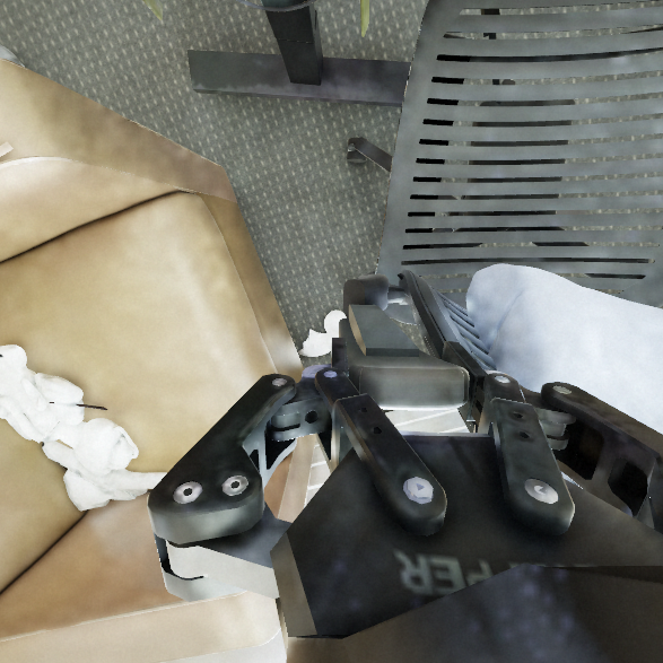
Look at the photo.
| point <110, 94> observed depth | 0.85 metres |
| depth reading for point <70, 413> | 0.61 metres |
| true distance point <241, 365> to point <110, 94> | 0.88 metres |
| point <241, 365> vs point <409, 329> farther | Point <409, 329> |
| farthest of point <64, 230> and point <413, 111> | Point <64, 230> |
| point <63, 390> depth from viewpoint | 0.59 metres |
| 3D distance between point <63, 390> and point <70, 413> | 0.05 metres |
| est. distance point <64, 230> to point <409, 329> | 0.88 metres |
